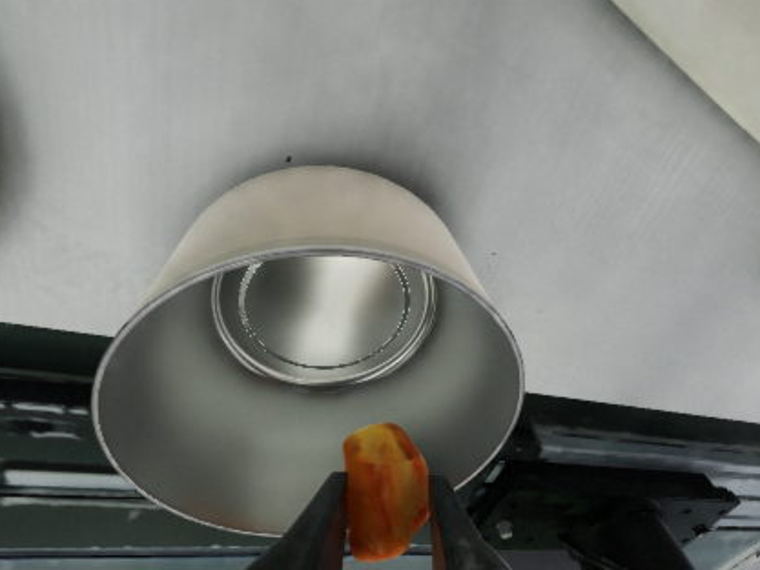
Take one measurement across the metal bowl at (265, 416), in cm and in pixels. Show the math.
Real span ≈ 12.4 cm
Edges: (212, 527), (433, 213)
Apparent span = √((433 - 212)² + (527 - 213)²) = 384 px
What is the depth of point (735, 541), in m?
0.385
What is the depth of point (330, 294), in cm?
15.6
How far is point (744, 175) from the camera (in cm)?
16.7
